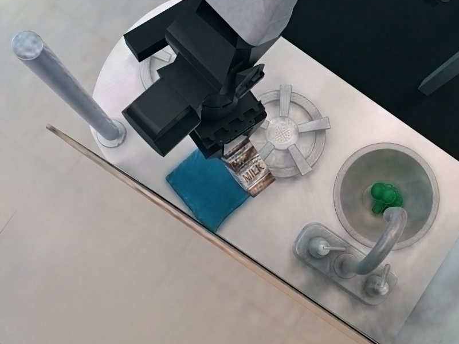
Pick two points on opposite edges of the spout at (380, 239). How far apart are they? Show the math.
Physical span ≈ 10.6 cm
Edge pixels: (352, 273), (405, 210)
Span in the image = √((405 − 352)² + (273 − 210)²) = 82 px
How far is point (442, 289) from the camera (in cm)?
77.6
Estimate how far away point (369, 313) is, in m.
0.82
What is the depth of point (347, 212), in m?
0.86
